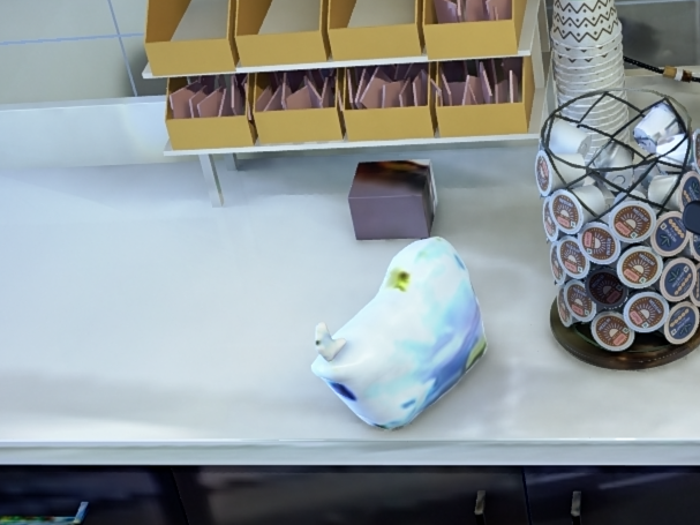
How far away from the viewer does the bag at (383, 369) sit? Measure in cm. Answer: 183
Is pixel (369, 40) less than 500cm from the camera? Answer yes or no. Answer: yes
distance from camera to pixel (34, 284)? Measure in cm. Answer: 224
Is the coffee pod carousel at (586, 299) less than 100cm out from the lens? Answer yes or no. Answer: no
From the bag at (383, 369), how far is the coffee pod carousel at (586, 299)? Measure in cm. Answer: 25
